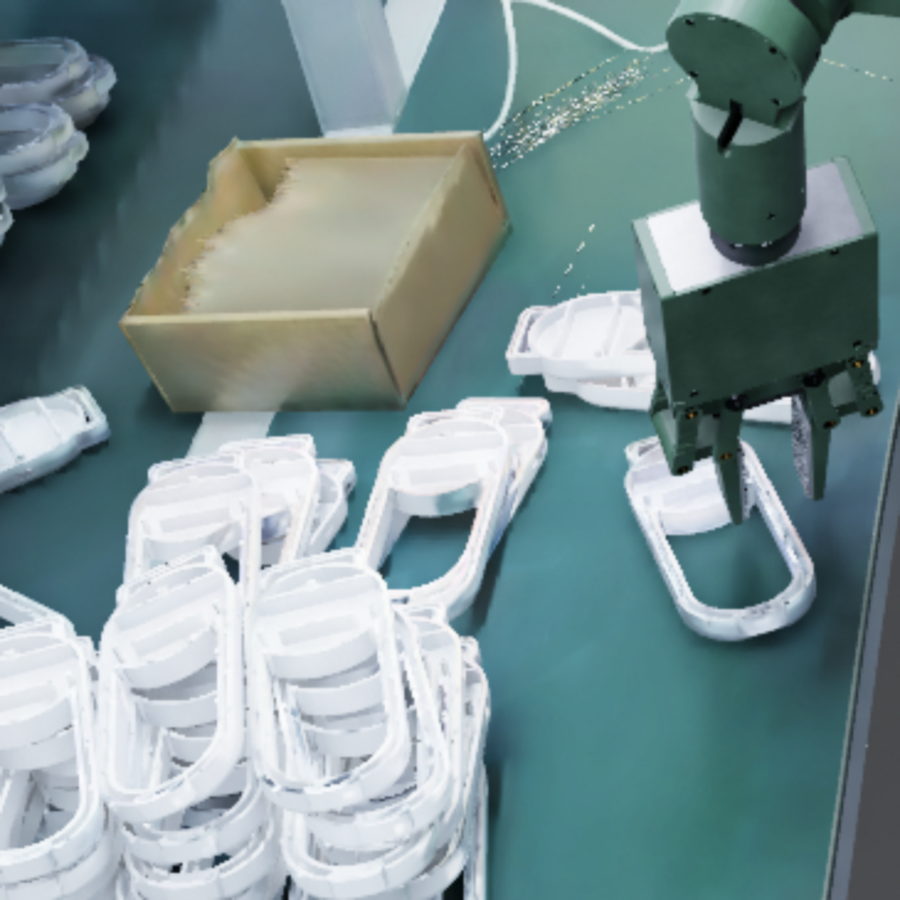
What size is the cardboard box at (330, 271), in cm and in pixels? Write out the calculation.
Physical span: about 18.1 cm
Opposite edges: (147, 274), (490, 270)
Span in the image = sqrt((490 - 147)^2 + (274 - 270)^2) = 343 px
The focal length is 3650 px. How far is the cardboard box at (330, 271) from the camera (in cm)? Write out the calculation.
Depth = focal length * physical span / span in the image = 3650 * 18.1 / 343 = 192.6 cm
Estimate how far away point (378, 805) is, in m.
1.55
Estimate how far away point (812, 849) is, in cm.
150.4
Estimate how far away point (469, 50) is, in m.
2.17
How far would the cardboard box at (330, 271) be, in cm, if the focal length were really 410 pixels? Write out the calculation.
Depth = focal length * physical span / span in the image = 410 * 18.1 / 343 = 21.6 cm
